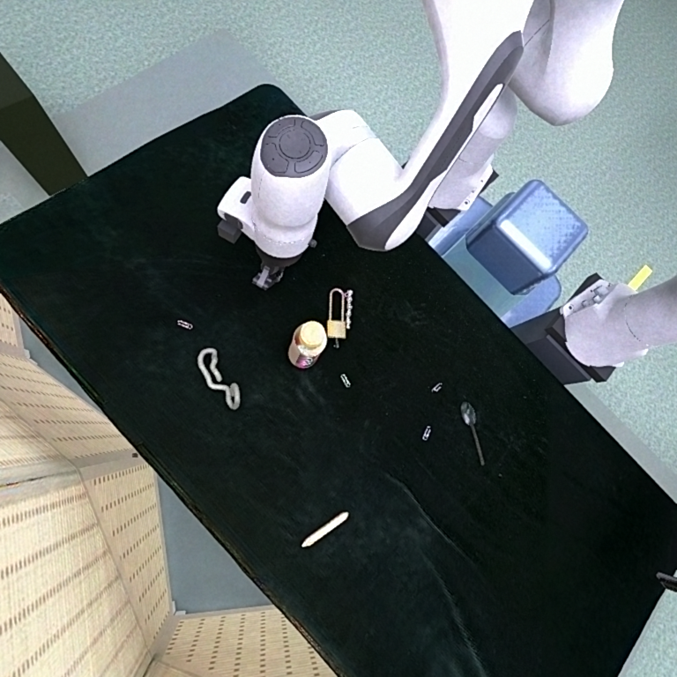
how far is it the bent cord @ 235,393 to the padlock @ 338,331
(Unit: cm) Answer: The straight-line distance between the bent cord @ 235,393 and the padlock @ 338,331 is 23 cm.
how far is it the spot at 371,279 to the spot at 526,80
(Unit: cm) Answer: The straight-line distance between the spot at 371,279 and the spot at 526,80 is 42 cm.
how far is it the spot at 346,364 to the spot at 409,249
(Unit: cm) Answer: The straight-line distance between the spot at 346,364 and the spot at 409,249 is 30 cm.
how far is it the spot at 241,372 to the spot at 409,256
(Unit: cm) Answer: The straight-line distance between the spot at 241,372 and the spot at 409,256 is 44 cm.
Which sits further from the lens, the spot at 409,256 or the bent cord @ 235,393? Answer: Between the bent cord @ 235,393 and the spot at 409,256, the greater distance from the camera belongs to the spot at 409,256.
